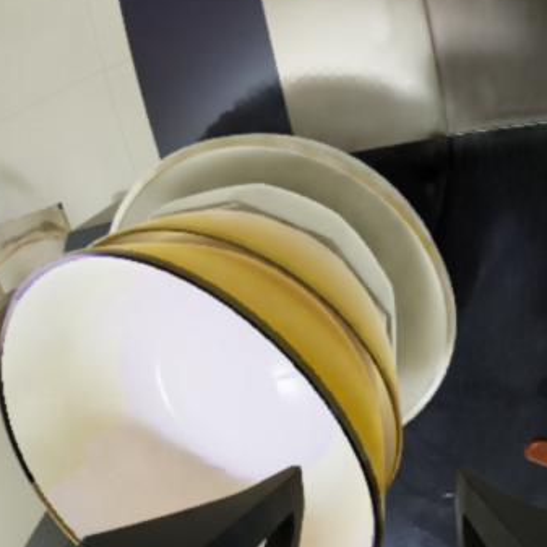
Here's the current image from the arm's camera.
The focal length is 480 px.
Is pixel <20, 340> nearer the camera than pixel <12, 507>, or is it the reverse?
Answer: pixel <20, 340>
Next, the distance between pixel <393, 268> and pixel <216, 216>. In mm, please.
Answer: About 109 mm apart.
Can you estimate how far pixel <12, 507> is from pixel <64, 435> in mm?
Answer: ~1564 mm
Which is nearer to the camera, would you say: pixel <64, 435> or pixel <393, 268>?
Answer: It looks like pixel <64, 435> is nearer.
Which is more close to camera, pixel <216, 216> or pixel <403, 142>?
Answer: pixel <216, 216>
